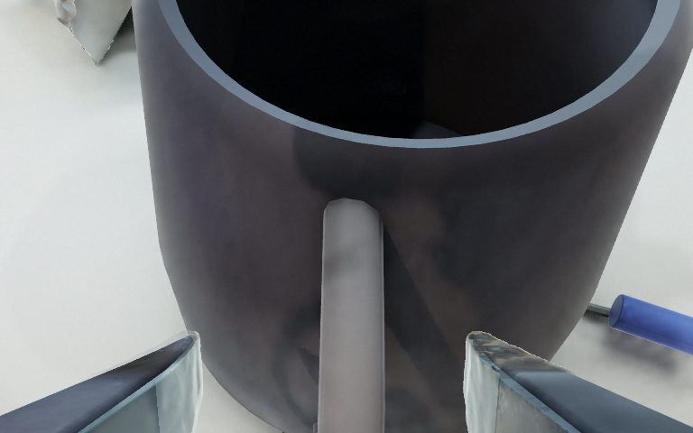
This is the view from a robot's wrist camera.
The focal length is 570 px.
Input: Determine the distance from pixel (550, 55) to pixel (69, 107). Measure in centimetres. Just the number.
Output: 23.3
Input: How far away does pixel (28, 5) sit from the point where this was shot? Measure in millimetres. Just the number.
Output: 323
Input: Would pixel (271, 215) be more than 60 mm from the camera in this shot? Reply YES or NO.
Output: YES.
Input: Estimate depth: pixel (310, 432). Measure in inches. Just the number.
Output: 7.9
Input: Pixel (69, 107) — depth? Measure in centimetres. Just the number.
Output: 29.1
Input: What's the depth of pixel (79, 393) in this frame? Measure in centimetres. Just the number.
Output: 7.2
